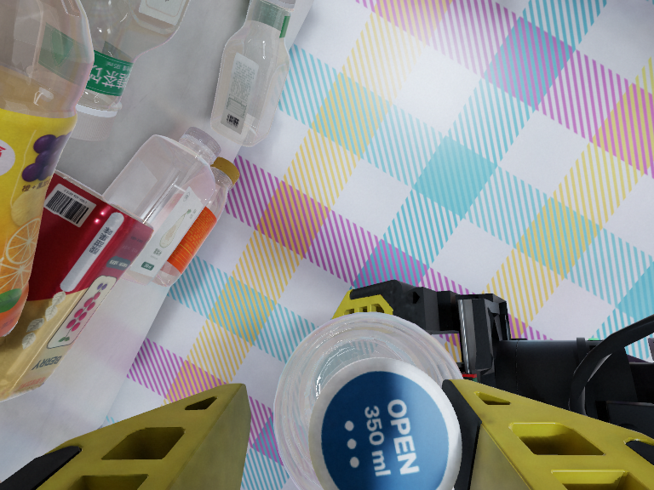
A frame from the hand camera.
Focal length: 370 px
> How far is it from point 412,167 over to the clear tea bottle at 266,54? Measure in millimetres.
Around 271 millimeters.
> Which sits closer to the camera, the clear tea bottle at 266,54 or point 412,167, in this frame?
Should be the clear tea bottle at 266,54.
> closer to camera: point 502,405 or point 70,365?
Pretty sure it's point 502,405.
